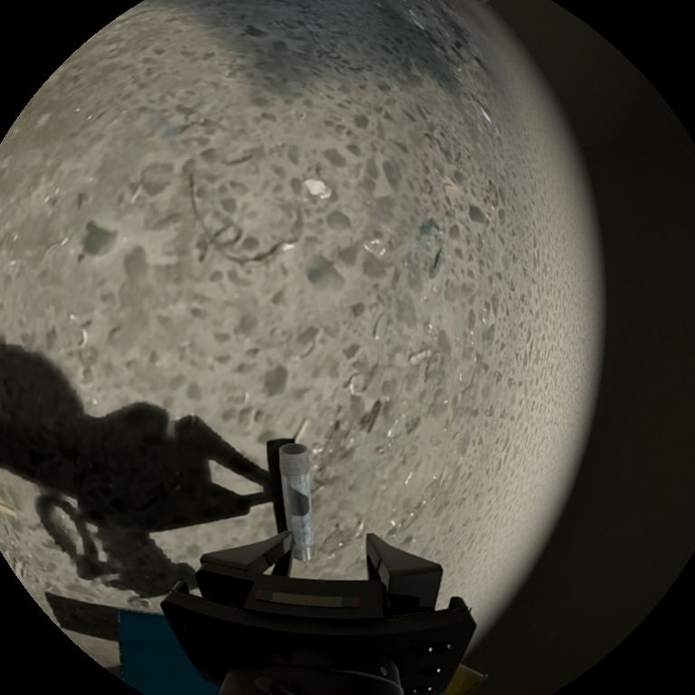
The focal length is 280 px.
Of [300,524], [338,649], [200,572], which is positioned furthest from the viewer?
[300,524]

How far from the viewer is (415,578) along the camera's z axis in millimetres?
74

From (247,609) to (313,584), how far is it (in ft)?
0.08

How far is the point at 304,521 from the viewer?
167 millimetres

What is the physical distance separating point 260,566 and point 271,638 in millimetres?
42

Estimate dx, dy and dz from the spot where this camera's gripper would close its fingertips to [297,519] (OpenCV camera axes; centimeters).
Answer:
(-2.4, -0.2, 2.1)

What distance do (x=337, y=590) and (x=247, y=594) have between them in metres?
0.03

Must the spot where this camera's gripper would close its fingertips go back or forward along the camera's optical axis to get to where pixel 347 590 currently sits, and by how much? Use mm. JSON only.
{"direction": "back", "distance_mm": 77}

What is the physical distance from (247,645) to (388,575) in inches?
2.21

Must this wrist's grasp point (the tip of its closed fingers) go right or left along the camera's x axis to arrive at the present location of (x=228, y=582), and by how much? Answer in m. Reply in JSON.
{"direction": "left", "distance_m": 0.032}

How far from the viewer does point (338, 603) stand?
6.0 centimetres

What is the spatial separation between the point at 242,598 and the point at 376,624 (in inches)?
1.99

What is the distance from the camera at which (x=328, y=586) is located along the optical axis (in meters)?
0.07

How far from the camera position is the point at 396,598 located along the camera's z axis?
7.3cm

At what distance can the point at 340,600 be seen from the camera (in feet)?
0.20

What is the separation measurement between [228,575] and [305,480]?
98 mm

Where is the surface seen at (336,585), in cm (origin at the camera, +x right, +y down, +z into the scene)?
(-0.4, 8.1, 7.0)

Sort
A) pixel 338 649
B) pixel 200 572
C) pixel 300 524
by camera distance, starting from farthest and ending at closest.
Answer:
pixel 300 524 > pixel 200 572 > pixel 338 649

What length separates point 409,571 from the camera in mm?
76

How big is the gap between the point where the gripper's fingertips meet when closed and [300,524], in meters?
0.03

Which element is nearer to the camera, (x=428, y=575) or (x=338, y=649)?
(x=338, y=649)

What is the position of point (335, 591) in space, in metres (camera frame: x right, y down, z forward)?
(-0.004, 0.081, 0.067)

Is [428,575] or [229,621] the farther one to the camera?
[428,575]

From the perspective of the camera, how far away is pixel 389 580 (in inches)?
2.93

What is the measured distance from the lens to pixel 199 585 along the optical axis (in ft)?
0.22

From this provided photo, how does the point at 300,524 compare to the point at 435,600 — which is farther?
the point at 300,524

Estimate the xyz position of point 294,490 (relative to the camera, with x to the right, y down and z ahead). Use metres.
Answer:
(-0.035, 0.093, 0.163)
